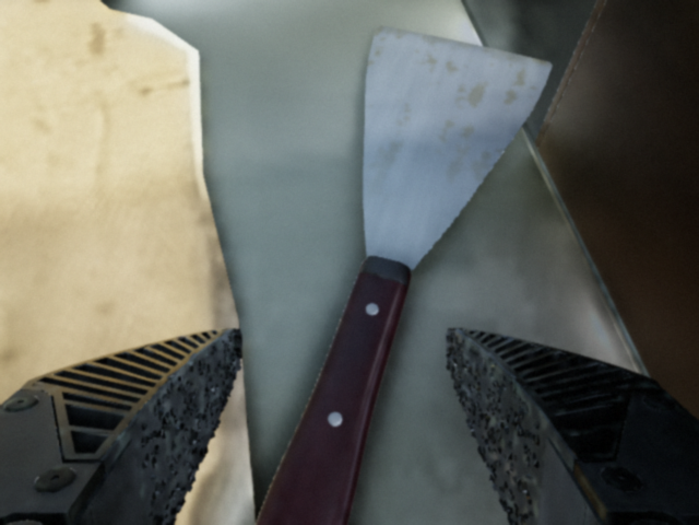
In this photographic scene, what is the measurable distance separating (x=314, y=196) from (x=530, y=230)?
8.5 centimetres

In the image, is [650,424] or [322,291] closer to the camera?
[650,424]

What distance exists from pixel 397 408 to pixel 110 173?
0.143 m

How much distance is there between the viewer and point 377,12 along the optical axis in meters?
0.274

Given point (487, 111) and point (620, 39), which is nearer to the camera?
point (620, 39)

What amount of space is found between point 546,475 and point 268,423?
0.342ft

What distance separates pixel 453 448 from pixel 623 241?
3.50 inches

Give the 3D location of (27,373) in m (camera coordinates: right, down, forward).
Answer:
(-0.103, 0.036, 0.174)

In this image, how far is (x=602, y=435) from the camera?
84mm

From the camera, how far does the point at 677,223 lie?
15.5 centimetres

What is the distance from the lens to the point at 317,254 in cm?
20.3

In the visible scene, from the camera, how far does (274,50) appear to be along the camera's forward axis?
10.19 inches

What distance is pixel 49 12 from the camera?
0.264 m

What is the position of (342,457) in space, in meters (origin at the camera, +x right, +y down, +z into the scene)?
(-0.002, 0.055, 0.153)

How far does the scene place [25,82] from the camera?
24.0 centimetres

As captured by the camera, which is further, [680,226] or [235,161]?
[235,161]

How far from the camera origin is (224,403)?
0.130m
